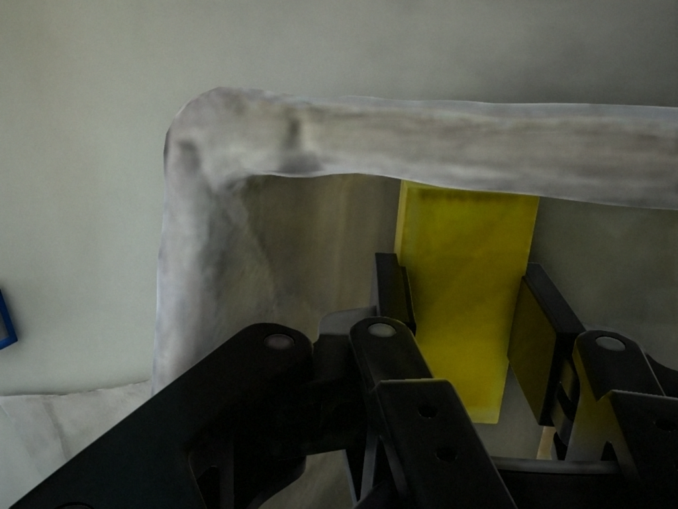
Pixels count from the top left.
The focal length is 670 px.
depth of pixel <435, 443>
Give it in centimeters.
about 8.5 cm

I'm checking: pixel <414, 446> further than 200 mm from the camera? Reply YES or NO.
NO

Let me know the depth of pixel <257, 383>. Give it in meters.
about 0.104 m

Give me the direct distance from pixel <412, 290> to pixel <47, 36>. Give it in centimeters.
about 16.4 cm

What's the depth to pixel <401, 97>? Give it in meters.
about 0.189 m

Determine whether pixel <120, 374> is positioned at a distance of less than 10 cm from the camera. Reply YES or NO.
NO

